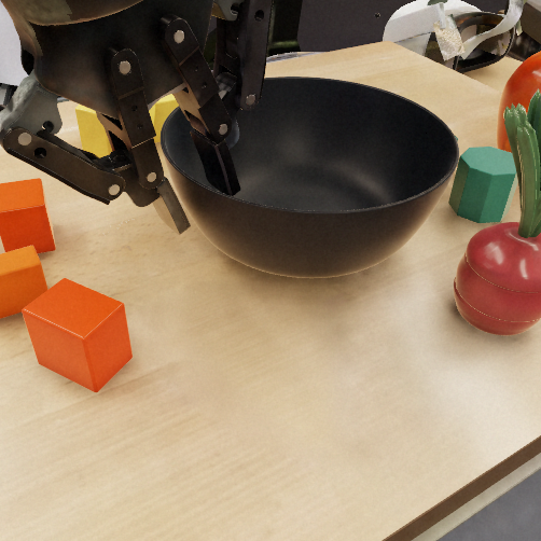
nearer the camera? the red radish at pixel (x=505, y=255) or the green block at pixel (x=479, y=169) the red radish
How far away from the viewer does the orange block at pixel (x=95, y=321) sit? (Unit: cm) around 26.4cm
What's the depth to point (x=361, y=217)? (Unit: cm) around 28.8cm
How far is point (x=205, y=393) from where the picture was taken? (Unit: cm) around 28.1cm
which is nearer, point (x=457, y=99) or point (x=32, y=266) point (x=32, y=266)
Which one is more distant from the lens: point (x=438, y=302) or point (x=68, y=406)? point (x=438, y=302)
